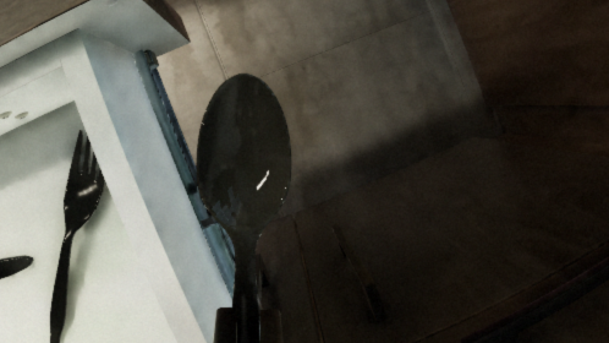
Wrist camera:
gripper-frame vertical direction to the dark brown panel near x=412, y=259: down
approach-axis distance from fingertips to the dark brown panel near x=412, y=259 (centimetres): 27.9
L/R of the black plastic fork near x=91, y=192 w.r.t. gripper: left
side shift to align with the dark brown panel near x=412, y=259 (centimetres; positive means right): 18.0
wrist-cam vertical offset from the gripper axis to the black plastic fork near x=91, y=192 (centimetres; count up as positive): 0.3
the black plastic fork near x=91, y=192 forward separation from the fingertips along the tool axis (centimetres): 11.8
